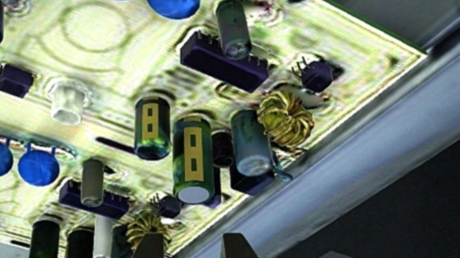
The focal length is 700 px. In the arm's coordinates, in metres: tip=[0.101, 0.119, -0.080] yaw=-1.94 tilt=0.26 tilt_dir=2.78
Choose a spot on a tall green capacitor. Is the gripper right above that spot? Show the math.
Tall green capacitor: pixel (197, 181)
Spot straight below the gripper: (190, 187)
Gap right in the picture ≈ 0.002 m
Gap up in the picture ≈ 0.002 m
Picture right, in the arm's axes = (cos(yaw), sin(yaw)) = (cos(-1.94), sin(-1.94)) = (-0.361, -0.933)
Picture up, in the arm's axes = (-sin(yaw), cos(yaw)) = (0.933, -0.361)
Move = gap right * picture right + gap up * picture up = 0.002 * (-0.361, -0.933) + 0.002 * (0.933, -0.361) = (0.001, -0.003) m
Target = tip + move = (0.101, 0.119) + (0.001, -0.003) = (0.102, 0.116) m
Distance to move = sqrt(0.001^2 + (-0.003)^2) = 0.003 m
Lined up (within 0.02 m)? 0.003 < 0.02, so yes
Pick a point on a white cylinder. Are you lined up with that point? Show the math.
White cylinder: pixel (101, 224)
Spot straight below the gripper: (190, 187)
Gap right in the picture ≈ -0.024 m
Gap up in the picture ≈ -0.041 m
Picture right, in the arm's axes = (cos(yaw), sin(yaw)) = (cos(-1.94), sin(-1.94)) = (-0.361, -0.933)
Picture up, in the arm's axes = (-sin(yaw), cos(yaw)) = (0.933, -0.361)
Move = gap right * picture right + gap up * picture up = -0.024 * (-0.361, -0.933) + (-0.041) * (0.933, -0.361) = (-0.030, 0.037) m
Target = tip + move = (0.101, 0.119) + (-0.030, 0.037) = (0.071, 0.156) m
Distance to move = sqrt((-0.030)^2 + 0.037^2) = 0.048 m
Lined up (within 0.02 m)? 0.048 >= 0.02, so no
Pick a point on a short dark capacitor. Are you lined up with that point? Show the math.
Short dark capacitor: pixel (46, 254)
Spot straight below the gripper: (190, 187)
Gap right in the picture ≈ -0.040 m
Gap up in the picture ≈ -0.047 m
Picture right, in the arm's axes = (cos(yaw), sin(yaw)) = (cos(-1.94), sin(-1.94)) = (-0.361, -0.933)
Picture up, in the arm's axes = (-sin(yaw), cos(yaw)) = (0.933, -0.361)
Move = gap right * picture right + gap up * picture up = -0.040 * (-0.361, -0.933) + (-0.047) * (0.933, -0.361) = (-0.029, 0.054) m
Target = tip + move = (0.101, 0.119) + (-0.029, 0.054) = (0.072, 0.173) m
Distance to move = sqrt((-0.029)^2 + 0.054^2) = 0.061 m
Lined up (within 0.02 m)? 0.061 >= 0.02, so no
